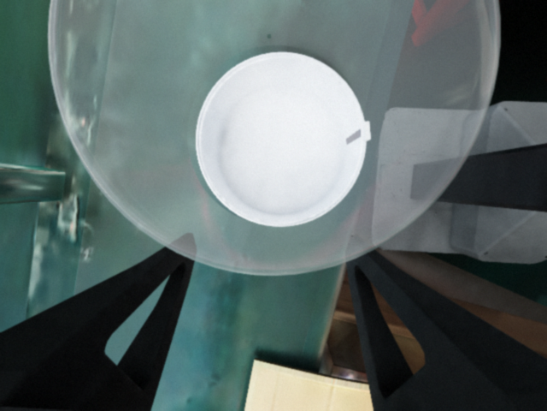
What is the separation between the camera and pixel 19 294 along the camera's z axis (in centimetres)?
32.8

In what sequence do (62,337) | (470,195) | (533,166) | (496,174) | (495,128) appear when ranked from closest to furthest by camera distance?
(62,337)
(533,166)
(496,174)
(470,195)
(495,128)

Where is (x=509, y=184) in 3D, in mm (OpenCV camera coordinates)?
(478, -42, 442)

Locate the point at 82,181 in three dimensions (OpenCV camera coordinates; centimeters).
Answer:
(-26.8, -3.4, 30.6)

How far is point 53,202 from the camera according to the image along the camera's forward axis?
30.8cm

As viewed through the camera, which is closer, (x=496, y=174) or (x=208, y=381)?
(x=208, y=381)

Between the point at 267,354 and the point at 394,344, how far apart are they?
0.291 meters

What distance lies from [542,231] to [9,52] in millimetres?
1170

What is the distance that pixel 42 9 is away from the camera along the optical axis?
29.2 centimetres

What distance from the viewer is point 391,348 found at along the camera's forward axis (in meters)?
0.088

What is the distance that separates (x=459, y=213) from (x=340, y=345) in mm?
681

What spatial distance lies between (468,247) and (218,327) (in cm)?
80.4

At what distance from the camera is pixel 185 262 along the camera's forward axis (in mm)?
107

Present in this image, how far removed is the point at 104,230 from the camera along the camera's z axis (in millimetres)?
313

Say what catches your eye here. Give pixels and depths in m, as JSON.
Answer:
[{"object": "green pole", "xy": [11, 187], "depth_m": 0.247}]

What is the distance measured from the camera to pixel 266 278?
0.312 metres

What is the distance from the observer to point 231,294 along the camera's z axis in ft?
1.036

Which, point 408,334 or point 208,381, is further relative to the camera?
point 408,334
